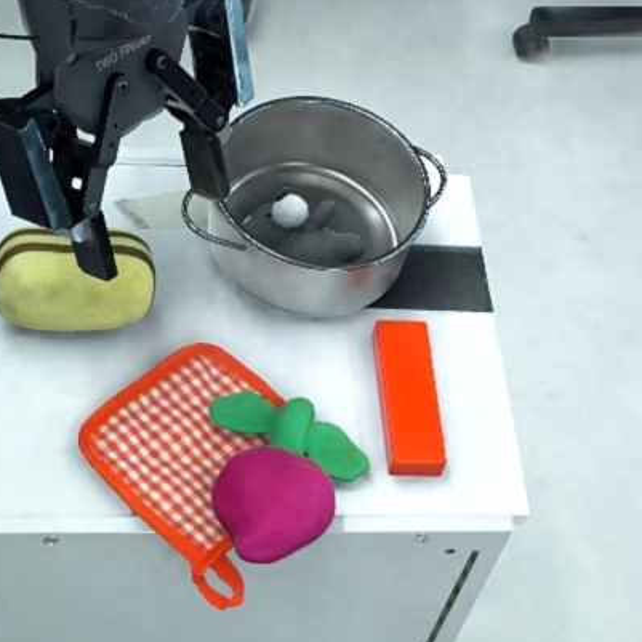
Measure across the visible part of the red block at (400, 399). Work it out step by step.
True span ≈ 3.1 cm
Edges: (379, 402), (436, 395)
Span in pixels = √((436 - 379)² + (402 - 395)²) = 57 px
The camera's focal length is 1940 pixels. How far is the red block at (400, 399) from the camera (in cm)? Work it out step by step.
Distance from the camera = focal length · true span / span in pixels = 1940 · 3.1 / 57 = 105.5 cm
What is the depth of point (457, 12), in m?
2.410
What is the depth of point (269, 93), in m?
2.290
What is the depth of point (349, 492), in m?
1.014
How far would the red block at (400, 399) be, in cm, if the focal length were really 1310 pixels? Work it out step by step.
Distance from the camera = focal length · true span / span in pixels = 1310 · 3.1 / 57 = 71.2 cm
